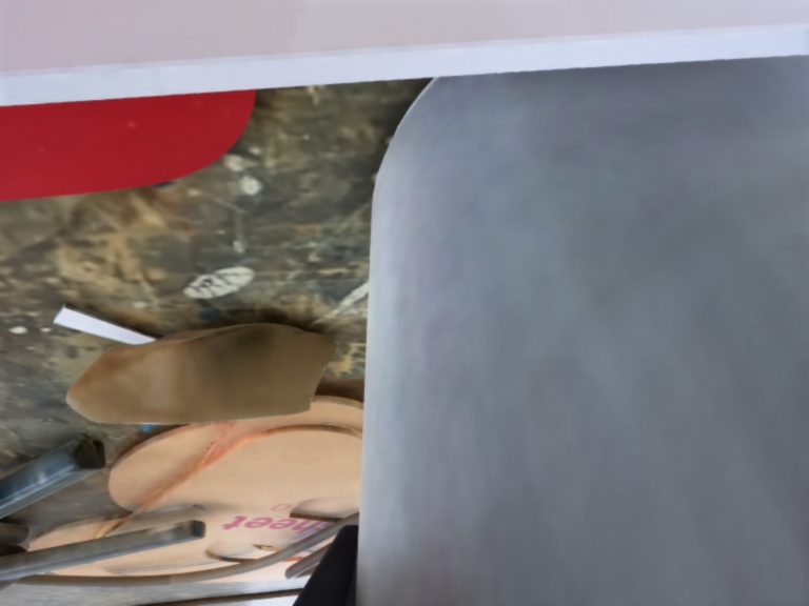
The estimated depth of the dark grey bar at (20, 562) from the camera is 0.28 metres.
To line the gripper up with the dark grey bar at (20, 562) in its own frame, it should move 0.19 metres to the left and 0.14 metres down.
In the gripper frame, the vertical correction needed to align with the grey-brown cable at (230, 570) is 0.20 metres down.
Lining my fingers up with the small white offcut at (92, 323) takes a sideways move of 0.09 metres to the left.
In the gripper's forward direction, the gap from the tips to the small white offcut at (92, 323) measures 0.07 metres.
